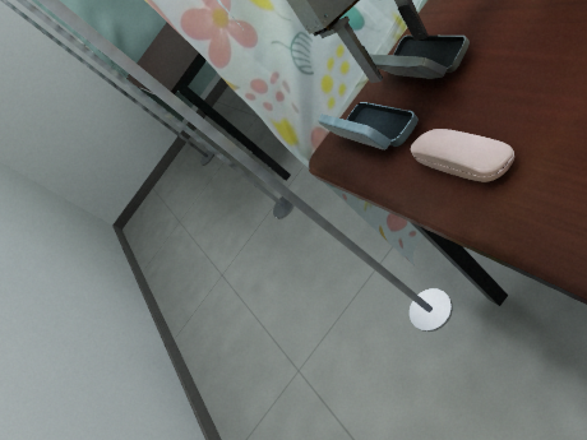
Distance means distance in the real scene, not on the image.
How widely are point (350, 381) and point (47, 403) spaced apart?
36.11 inches

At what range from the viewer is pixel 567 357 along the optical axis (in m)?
1.134

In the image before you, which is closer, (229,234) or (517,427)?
(517,427)

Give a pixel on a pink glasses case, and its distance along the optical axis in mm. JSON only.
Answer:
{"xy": [480, 157], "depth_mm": 618}

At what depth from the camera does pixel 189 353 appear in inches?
86.46

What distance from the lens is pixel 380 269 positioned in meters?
1.271

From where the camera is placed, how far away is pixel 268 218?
7.685 ft

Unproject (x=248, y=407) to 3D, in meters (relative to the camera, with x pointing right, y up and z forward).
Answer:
(-0.174, -0.721, 1.755)

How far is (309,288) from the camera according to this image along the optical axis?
1873 millimetres

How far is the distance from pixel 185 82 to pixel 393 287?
1.232 meters

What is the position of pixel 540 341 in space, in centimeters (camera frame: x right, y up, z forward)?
(63.1, -31.1, 119.5)

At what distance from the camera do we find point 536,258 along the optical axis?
0.535 metres

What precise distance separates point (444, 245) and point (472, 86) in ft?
1.508

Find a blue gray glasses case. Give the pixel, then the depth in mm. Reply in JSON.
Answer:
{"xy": [389, 126], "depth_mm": 834}

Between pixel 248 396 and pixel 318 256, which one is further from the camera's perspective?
pixel 318 256

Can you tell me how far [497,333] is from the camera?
1278 mm

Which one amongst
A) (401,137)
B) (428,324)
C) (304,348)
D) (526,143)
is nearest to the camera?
(526,143)

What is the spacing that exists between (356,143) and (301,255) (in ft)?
3.854

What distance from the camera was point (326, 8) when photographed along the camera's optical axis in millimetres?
577
